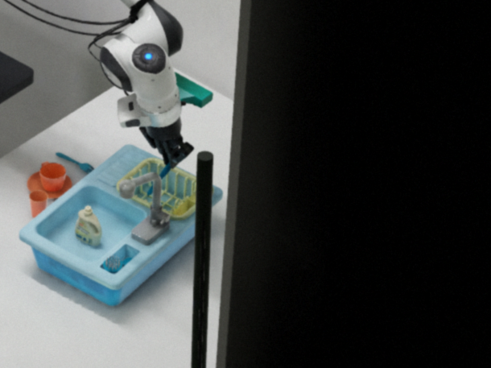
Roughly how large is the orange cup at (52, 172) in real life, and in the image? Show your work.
Actual size: about 6.6 cm
Edge pixels: (49, 190), (54, 162)
Size in the image = sqrt((54 - 49)^2 + (190 - 162)^2) = 28 px
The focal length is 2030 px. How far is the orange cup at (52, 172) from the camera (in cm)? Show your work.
Depth = focal length * actual size / size in the image = 2030 * 6.6 / 28 = 478.5 cm
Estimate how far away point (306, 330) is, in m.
2.917
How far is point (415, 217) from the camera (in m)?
2.971
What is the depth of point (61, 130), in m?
4.685
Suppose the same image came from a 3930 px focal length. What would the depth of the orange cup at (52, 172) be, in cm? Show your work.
Depth = focal length * actual size / size in the image = 3930 * 6.6 / 28 = 926.4 cm
